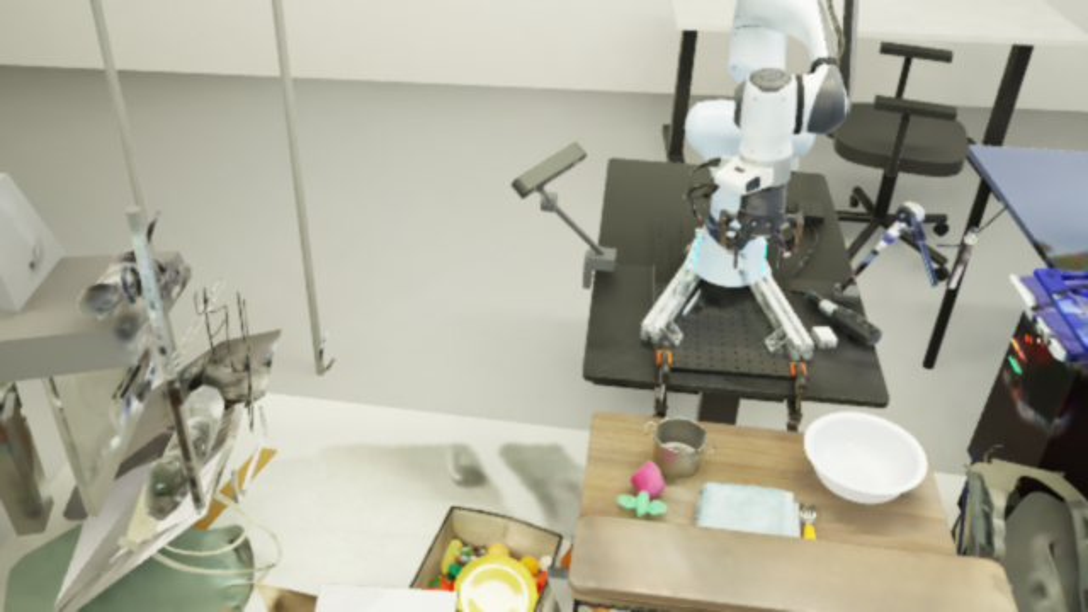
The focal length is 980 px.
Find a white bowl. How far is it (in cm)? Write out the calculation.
Location: (895, 461)
Edge pixels: (807, 457), (926, 457)
Span in the image = 926 - 807 = 119 px
Actual span ≈ 21.0 cm
Distance from the camera = focal length × actual span / span in the image = 980 × 21.0 / 119 = 172.9 cm
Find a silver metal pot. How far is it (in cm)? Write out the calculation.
Location: (680, 454)
Edge pixels: (679, 418), (679, 478)
Span in the image = 478 - 418 = 60 px
Actual span ≈ 11.4 cm
Distance from the camera = focal length × actual span / span in the image = 980 × 11.4 / 60 = 186.2 cm
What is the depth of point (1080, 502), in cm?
219.2
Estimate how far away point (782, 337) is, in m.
2.00
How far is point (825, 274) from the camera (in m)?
2.29
